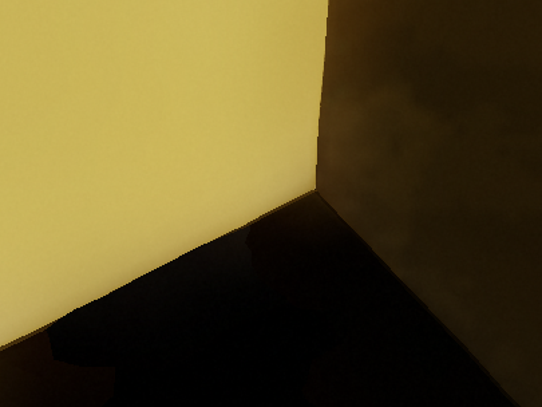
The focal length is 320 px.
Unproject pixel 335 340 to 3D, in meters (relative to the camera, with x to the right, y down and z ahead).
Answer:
(0.073, 0.148, 0.373)

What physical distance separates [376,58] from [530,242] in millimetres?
193

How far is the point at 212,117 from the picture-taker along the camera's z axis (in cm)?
32.3

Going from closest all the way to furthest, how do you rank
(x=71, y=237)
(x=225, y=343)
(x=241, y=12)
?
(x=241, y=12), (x=71, y=237), (x=225, y=343)

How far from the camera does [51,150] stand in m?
0.267

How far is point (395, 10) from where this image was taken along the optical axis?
9.41 inches

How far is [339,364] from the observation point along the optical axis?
0.358 meters

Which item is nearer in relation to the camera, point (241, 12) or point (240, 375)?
point (241, 12)

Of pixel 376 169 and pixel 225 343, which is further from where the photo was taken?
pixel 225 343

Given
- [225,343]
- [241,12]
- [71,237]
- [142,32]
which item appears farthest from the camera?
[225,343]

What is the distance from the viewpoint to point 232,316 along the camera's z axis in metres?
0.396

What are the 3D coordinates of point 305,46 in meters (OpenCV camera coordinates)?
(0.037, -0.166, 0.321)

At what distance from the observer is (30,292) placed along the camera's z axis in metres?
0.360

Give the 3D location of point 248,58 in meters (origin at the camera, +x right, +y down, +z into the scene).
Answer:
(-0.021, -0.141, 0.299)

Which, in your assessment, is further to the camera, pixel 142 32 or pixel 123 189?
pixel 123 189

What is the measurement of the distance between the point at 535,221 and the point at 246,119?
0.270 m

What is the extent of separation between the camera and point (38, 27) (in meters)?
0.209

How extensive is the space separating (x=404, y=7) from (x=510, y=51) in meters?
0.088

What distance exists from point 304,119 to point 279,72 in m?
0.081

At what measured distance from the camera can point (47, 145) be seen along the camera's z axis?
10.35 inches

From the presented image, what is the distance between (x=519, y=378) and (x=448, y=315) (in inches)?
2.94

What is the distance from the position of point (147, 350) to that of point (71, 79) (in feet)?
0.937

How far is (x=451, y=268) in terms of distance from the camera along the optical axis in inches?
12.59
